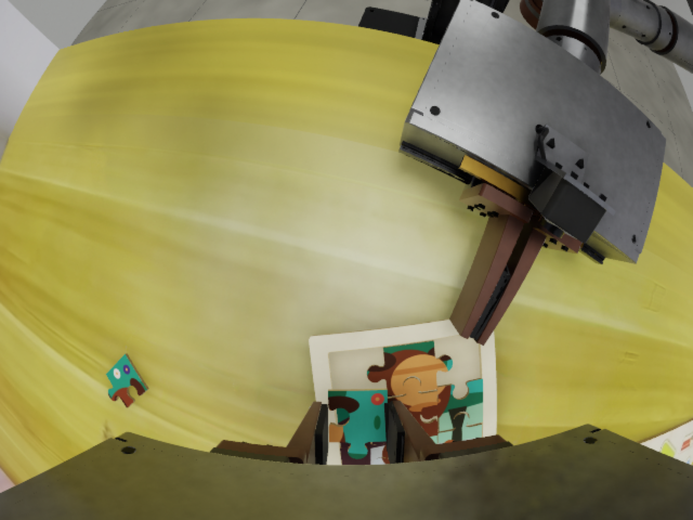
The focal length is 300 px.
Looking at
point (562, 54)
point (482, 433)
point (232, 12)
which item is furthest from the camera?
point (232, 12)

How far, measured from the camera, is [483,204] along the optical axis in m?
0.13

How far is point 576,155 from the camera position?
0.345ft

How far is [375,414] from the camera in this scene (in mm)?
137

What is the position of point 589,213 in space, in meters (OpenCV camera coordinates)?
(0.087, -0.017, 0.084)

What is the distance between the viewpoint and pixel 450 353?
163 millimetres

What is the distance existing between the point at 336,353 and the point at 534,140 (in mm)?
148

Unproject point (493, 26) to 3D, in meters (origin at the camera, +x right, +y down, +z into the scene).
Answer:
(0.070, -0.112, 0.103)

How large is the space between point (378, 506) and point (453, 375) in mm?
130

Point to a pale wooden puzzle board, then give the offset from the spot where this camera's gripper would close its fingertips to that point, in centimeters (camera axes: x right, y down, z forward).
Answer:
(356, 351), offset (0.1, -3.1, 3.0)

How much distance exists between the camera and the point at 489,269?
0.417ft

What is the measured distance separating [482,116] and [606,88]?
8.4 cm

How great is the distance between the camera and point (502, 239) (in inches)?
4.91

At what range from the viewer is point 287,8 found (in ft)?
3.52

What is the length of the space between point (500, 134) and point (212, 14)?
1.71 metres

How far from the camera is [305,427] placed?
104 mm

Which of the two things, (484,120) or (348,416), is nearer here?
(484,120)

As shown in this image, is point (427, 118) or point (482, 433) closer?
point (427, 118)
